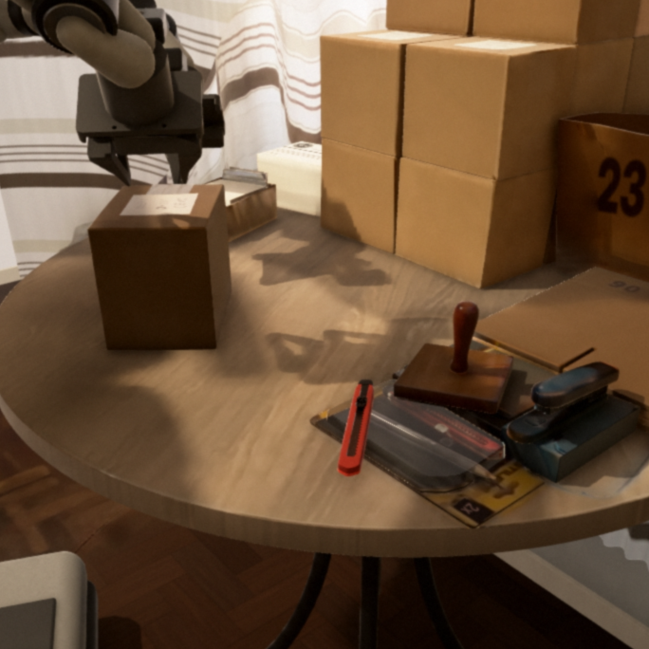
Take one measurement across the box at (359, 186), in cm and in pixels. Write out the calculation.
Actual span ≈ 12.6 cm
Edge pixels: (355, 239), (362, 148)
Span in pixels = √((362 − 355)² + (239 − 148)²) = 91 px
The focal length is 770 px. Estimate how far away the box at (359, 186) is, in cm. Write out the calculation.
Depth = focal length × actual span ÷ span in pixels = 770 × 12.6 ÷ 91 = 106.6 cm
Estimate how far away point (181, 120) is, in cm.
62.9
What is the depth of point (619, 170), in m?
0.816
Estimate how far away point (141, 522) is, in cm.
169.1
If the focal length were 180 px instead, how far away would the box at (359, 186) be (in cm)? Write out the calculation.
Depth = focal length × actual span ÷ span in pixels = 180 × 12.6 ÷ 91 = 24.9 cm
